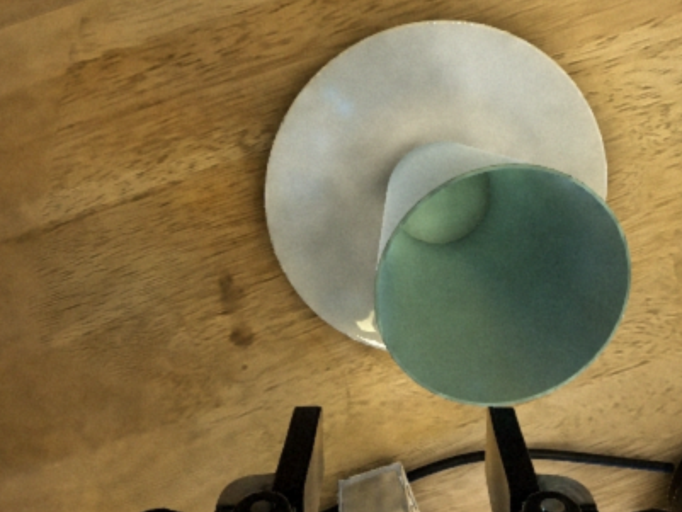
### what depth is the surface at (152, 334) at
around 0.367m

### Give me the depth of the light green cup near (483, 298).
around 0.294m

### How far away does the white napkin holder near (398, 468) sit from the point where this was shot?
around 0.389m

### Camera-to-black power cord near (625, 463) range?
around 0.395m

### Checking: how far is the surface at (327, 346) from the surface at (267, 210)?
around 0.091m

